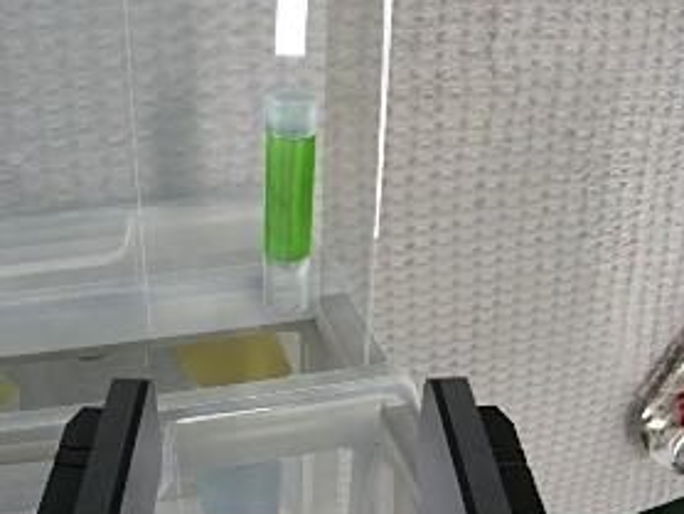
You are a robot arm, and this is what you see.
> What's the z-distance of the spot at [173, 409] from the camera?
203 millimetres
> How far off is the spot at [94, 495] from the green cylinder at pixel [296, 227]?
141 millimetres
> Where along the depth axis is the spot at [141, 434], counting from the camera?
125 millimetres
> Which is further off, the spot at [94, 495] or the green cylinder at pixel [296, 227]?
the green cylinder at pixel [296, 227]
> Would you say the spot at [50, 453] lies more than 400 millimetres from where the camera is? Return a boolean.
false
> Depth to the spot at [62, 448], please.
123 millimetres
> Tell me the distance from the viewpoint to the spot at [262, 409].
207 millimetres
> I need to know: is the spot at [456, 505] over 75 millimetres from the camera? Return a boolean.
true
